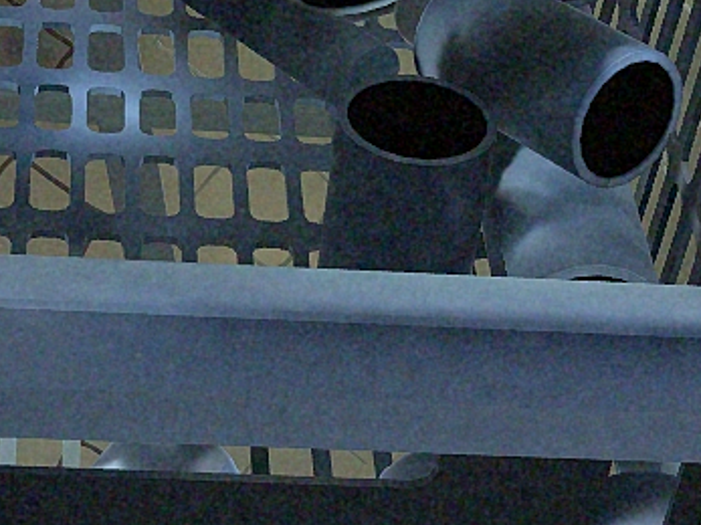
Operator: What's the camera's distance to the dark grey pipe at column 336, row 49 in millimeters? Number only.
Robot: 711
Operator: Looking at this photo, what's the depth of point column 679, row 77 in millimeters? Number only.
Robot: 622
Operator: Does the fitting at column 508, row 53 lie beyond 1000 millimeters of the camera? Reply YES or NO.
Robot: NO
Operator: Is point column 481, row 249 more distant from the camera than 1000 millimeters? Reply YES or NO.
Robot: NO
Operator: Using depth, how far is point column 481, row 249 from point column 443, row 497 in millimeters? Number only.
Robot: 274
